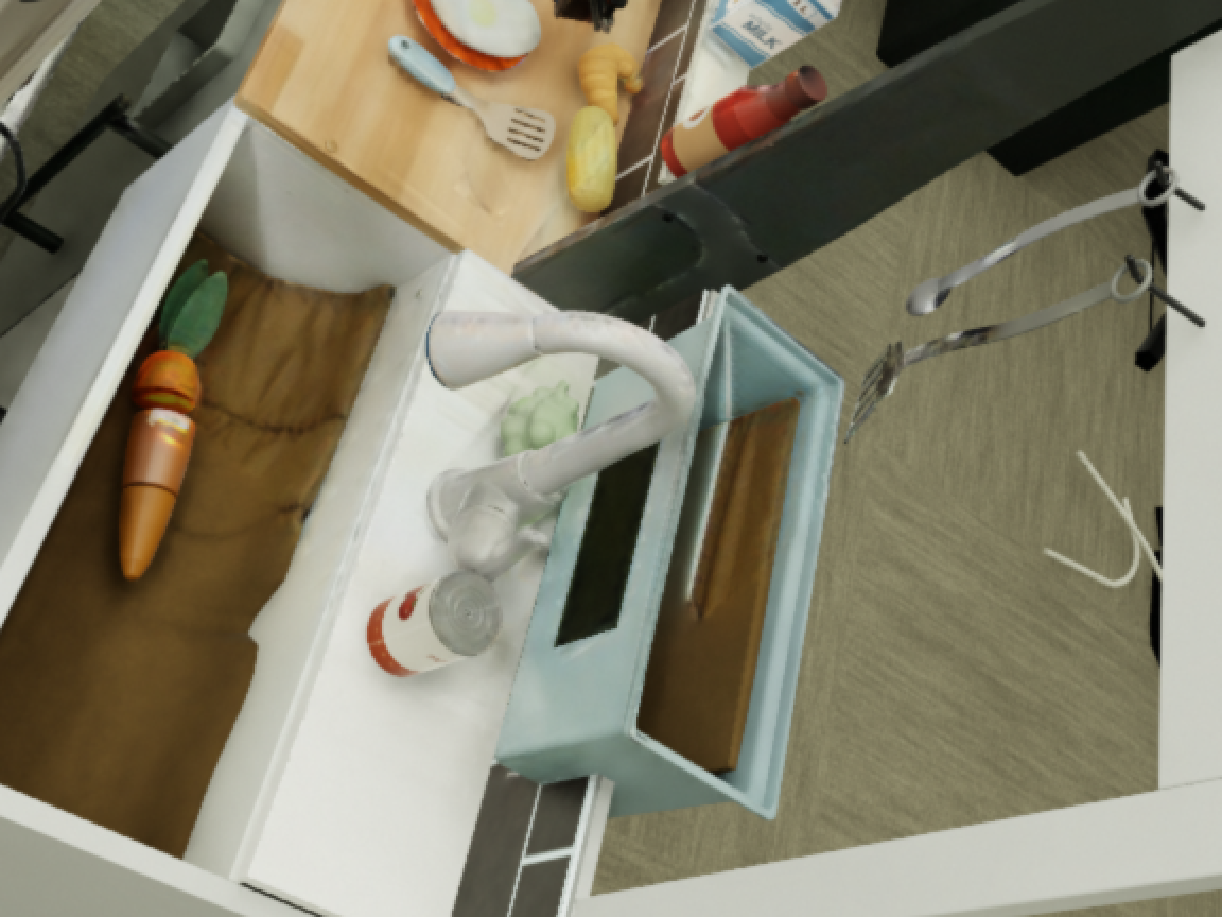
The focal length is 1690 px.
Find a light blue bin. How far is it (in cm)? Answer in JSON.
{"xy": [658, 659], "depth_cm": 89.1}
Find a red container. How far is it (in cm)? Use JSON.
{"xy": [741, 111], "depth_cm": 90.6}
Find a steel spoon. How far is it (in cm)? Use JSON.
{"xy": [928, 300], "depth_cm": 78.8}
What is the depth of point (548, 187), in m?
1.073
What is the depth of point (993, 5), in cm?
231.1
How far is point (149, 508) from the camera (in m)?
0.917
